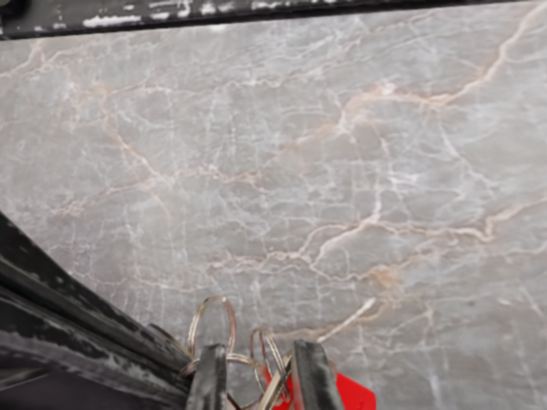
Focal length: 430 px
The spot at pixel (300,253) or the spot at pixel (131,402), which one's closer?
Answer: The spot at pixel (131,402).
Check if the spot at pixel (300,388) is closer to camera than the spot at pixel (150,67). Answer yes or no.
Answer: Yes.
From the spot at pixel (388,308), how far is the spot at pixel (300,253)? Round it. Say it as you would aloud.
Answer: Five centimetres.
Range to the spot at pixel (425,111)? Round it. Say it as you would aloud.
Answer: Twenty-two centimetres.
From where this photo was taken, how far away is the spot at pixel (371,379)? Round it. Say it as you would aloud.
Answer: Twenty centimetres.
